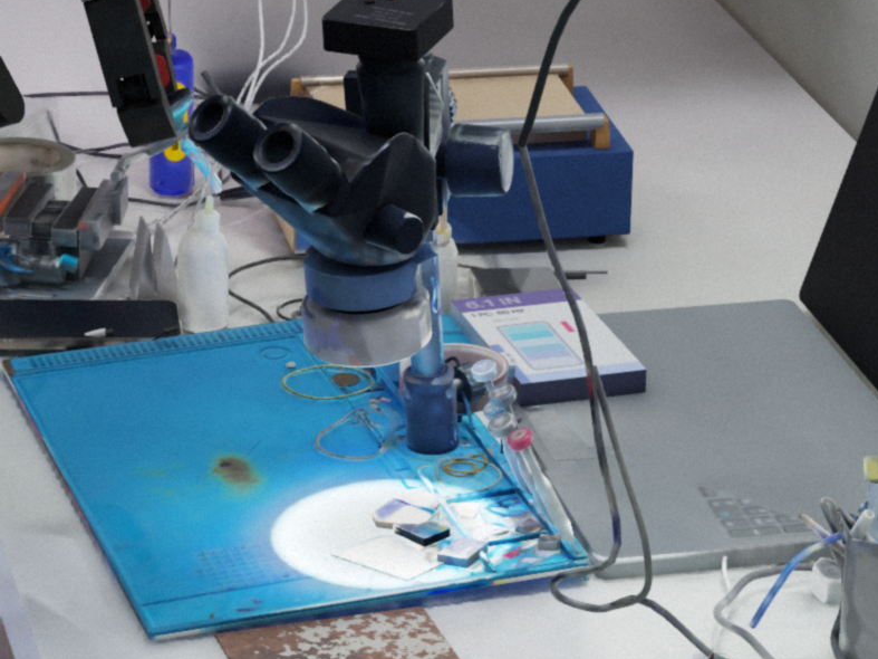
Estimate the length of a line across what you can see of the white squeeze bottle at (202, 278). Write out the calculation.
Real size ~ 4.1 cm
Edges: (177, 278), (228, 278)
Size in the image = 228 - 177 = 51 px
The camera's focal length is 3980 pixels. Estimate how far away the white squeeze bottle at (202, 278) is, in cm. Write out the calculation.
Depth = focal length * real size / size in the image = 3980 * 4.1 / 51 = 320.0 cm
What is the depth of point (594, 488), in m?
2.95
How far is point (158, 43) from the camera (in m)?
3.33
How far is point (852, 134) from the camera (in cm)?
381.3
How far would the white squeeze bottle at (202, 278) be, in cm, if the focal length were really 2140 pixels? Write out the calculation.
Depth = focal length * real size / size in the image = 2140 * 4.1 / 51 = 172.0 cm
